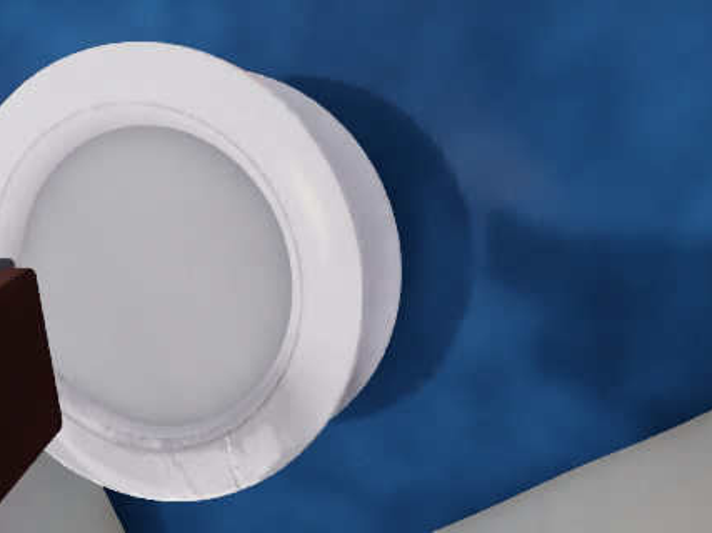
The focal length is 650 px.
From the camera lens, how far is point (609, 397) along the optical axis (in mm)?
214

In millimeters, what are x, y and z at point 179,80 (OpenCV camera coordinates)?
(-44, -46, 163)

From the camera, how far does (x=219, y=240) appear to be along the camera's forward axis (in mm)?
173

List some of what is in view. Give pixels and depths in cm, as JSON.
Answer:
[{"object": "downlight", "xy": [252, 255], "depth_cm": 17.1}]

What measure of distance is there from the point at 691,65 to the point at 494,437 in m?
0.136

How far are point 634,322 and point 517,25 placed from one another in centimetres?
10.2

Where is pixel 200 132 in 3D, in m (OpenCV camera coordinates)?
(-0.039, -0.034, 0.165)

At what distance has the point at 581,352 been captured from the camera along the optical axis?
21.4cm

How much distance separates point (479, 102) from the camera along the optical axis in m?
0.214

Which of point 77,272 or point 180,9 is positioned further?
point 180,9

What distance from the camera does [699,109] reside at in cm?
19.8

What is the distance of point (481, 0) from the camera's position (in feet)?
0.691

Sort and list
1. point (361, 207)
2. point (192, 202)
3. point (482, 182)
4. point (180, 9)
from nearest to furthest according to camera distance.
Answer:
point (192, 202)
point (361, 207)
point (482, 182)
point (180, 9)

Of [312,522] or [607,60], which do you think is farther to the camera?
[312,522]

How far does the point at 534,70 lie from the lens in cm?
20.8

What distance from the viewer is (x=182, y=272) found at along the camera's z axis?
0.580 ft

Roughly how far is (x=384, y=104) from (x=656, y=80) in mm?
86

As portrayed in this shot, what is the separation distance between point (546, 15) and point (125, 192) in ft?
0.459
